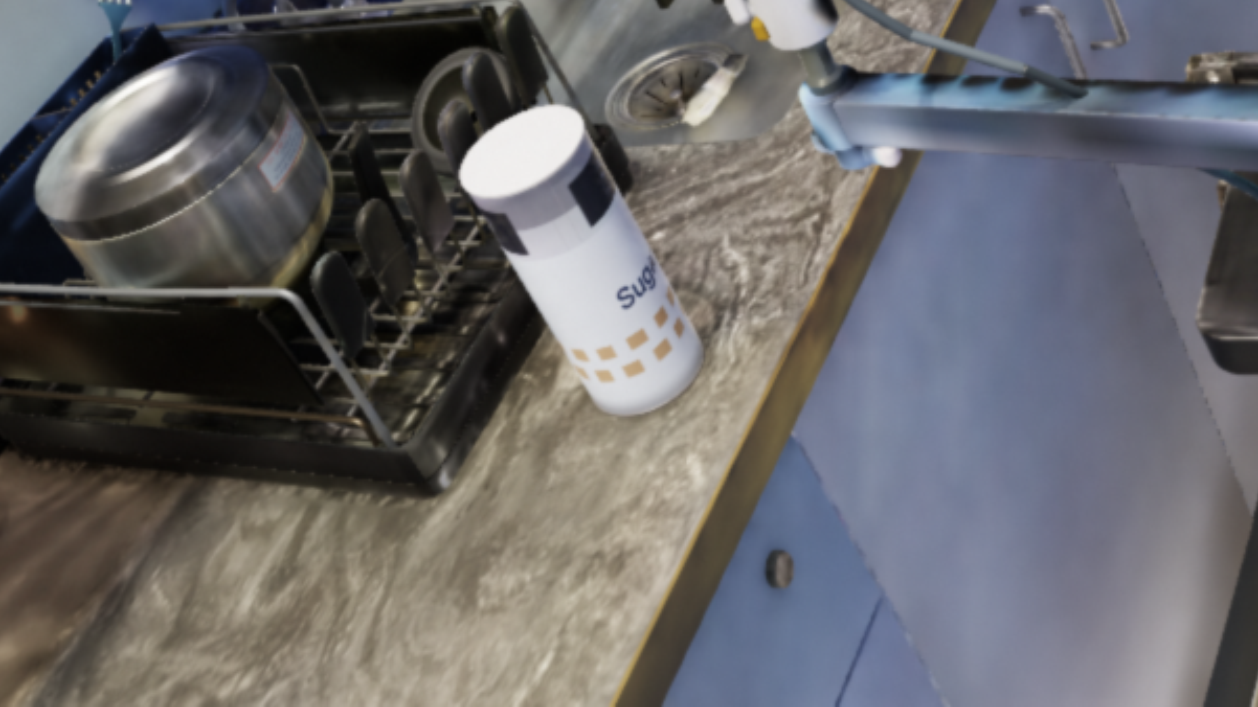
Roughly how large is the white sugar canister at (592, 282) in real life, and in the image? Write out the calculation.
Actual span ~ 19.2 cm
Edges: (504, 119), (659, 407)
Apparent span = sqrt((659 - 504)**2 + (407 - 119)**2) = 327 px
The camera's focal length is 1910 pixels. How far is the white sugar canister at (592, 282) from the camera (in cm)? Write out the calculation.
Distance from the camera = focal length * actual span / apparent span = 1910 * 19.2 / 327 = 112.1 cm
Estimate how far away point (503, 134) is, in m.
1.075
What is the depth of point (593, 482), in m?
1.095
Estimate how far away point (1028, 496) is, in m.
1.388
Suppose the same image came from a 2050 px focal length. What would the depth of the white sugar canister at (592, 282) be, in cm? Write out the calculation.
Distance from the camera = focal length * actual span / apparent span = 2050 * 19.2 / 327 = 120.4 cm
